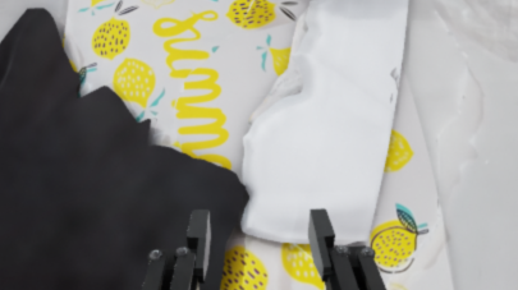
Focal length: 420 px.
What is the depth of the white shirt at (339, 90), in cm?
35.1
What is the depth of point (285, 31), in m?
0.359
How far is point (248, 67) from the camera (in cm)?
34.8
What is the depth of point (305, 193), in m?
0.296
